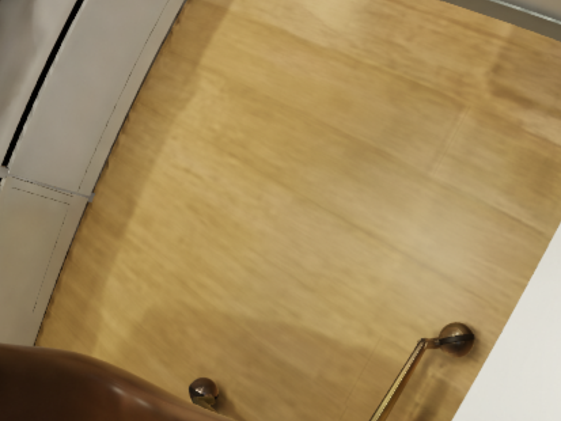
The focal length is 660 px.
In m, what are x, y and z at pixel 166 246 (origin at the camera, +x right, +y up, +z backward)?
(-0.246, -0.075, -1.394)

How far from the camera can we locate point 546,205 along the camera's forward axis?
967 mm

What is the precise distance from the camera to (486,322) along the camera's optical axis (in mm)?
984

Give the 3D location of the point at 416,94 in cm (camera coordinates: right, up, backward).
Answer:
(23.8, 20.8, -113.6)

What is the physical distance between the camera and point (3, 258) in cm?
141.6

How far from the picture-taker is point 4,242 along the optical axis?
1.403m

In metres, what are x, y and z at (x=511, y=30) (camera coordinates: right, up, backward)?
(0.392, 0.319, -1.059)

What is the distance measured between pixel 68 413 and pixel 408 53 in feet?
2.746

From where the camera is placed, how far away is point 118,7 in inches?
54.33

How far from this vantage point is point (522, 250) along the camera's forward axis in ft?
3.201

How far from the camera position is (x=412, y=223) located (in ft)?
3.578

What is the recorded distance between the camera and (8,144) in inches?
52.02

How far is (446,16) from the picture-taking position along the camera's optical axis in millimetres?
1135
